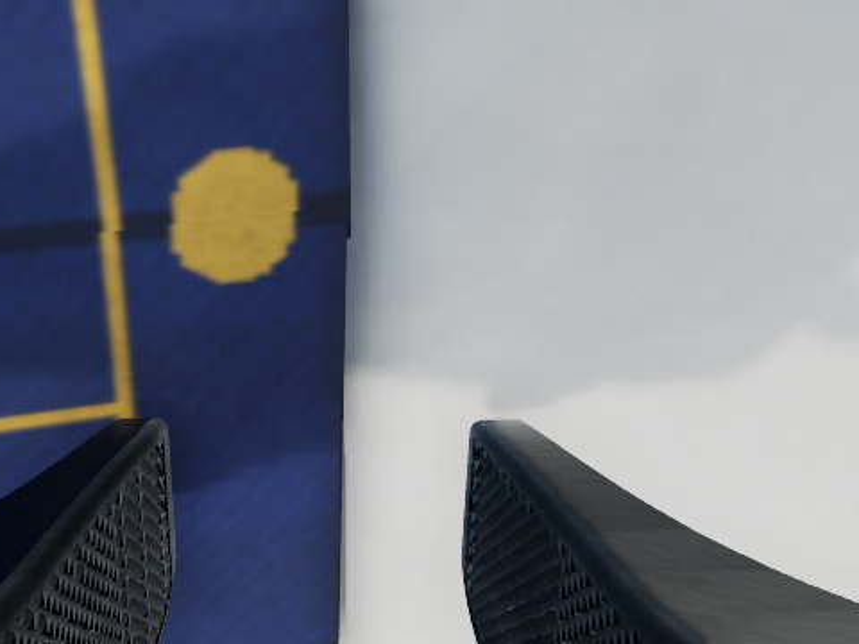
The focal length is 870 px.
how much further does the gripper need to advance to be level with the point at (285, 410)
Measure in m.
0.015 m

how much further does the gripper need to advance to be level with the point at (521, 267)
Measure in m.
0.026 m

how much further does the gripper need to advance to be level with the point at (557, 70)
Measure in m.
0.025 m

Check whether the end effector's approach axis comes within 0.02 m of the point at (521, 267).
No

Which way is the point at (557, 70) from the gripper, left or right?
Right

